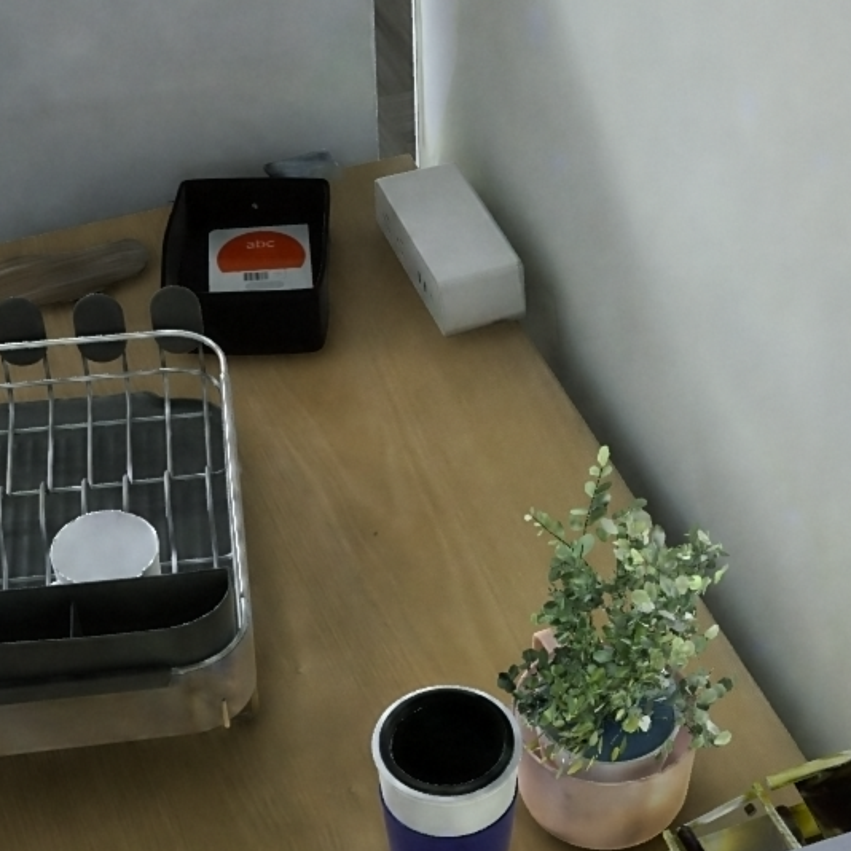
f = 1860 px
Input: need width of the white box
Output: 0.09 m
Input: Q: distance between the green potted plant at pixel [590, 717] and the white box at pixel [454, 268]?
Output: 0.60 m
